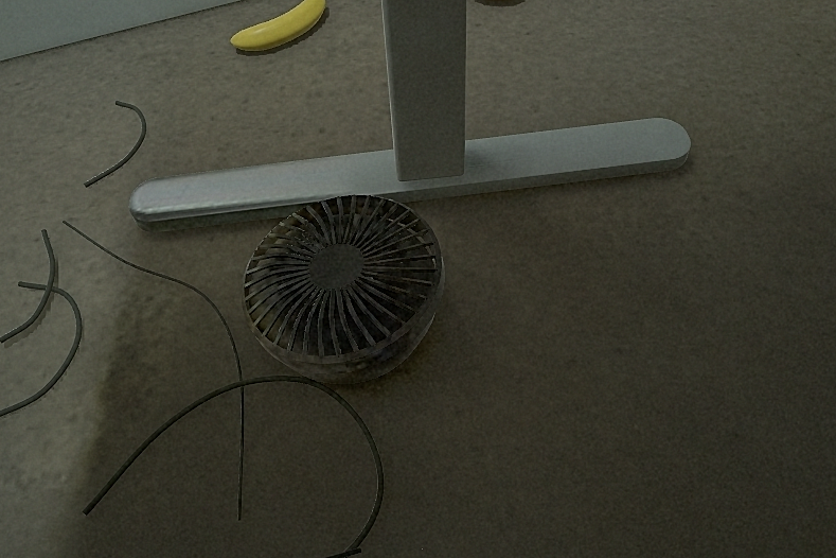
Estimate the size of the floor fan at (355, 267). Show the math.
Actual span ≈ 20.7 cm
Edge pixels: (291, 369), (397, 201)
Span in pixels = √((397 - 291)² + (369 - 201)²) = 199 px
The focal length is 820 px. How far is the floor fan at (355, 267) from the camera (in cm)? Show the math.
Depth = focal length × actual span / span in pixels = 820 × 20.7 / 199 = 85.3 cm
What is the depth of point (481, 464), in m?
0.767
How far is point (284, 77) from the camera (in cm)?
113.6
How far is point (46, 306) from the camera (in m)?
0.917
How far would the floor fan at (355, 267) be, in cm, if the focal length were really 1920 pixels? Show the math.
Depth = focal length × actual span / span in pixels = 1920 × 20.7 / 199 = 199.7 cm
